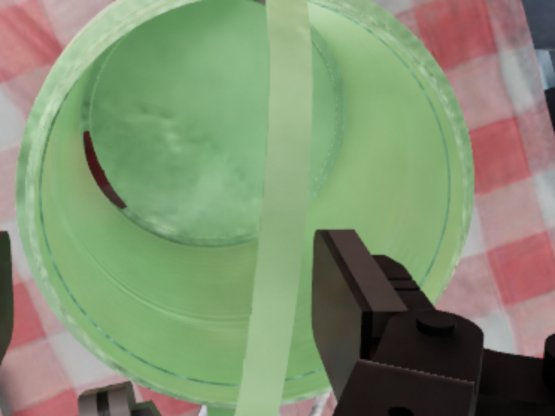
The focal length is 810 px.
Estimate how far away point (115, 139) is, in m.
0.363
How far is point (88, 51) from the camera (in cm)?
24.1
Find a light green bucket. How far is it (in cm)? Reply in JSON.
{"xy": [190, 60], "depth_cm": 35.7}
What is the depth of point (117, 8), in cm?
24.2
